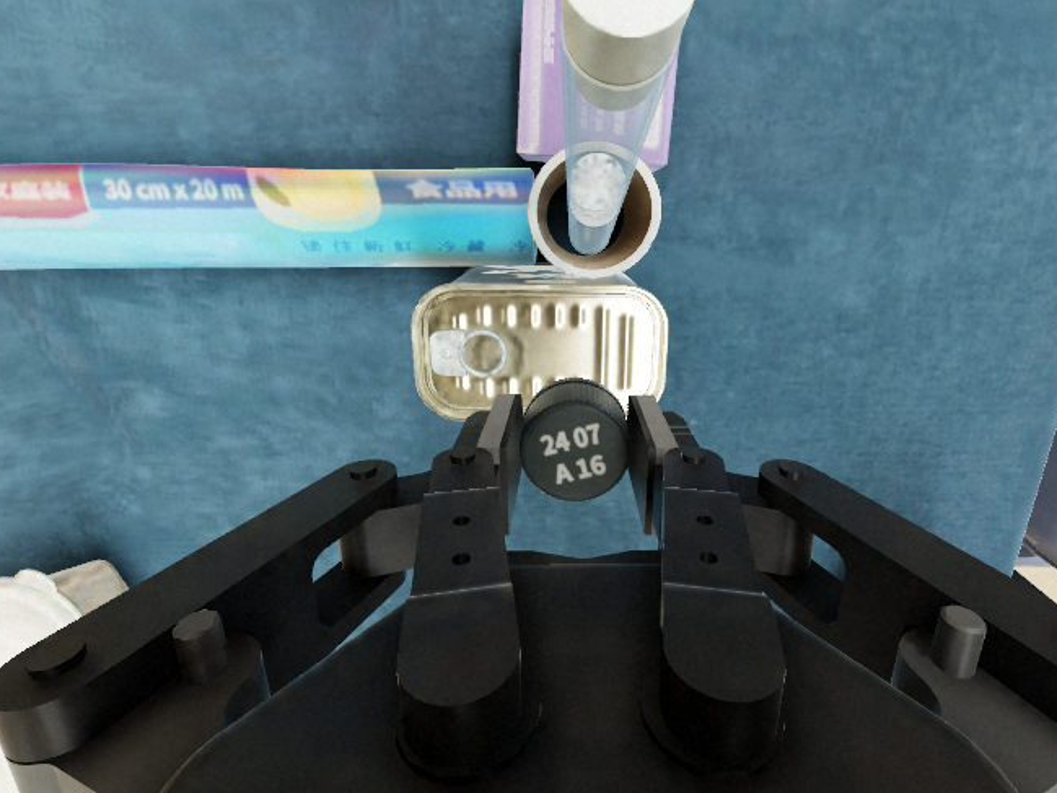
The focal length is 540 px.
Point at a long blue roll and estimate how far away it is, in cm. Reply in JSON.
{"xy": [48, 220], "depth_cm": 23.3}
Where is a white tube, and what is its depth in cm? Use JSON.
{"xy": [642, 222], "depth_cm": 21.0}
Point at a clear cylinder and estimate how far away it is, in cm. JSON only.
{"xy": [596, 165], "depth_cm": 13.2}
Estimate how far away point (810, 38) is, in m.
0.260
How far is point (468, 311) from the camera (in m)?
0.205
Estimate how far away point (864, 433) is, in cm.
32.2
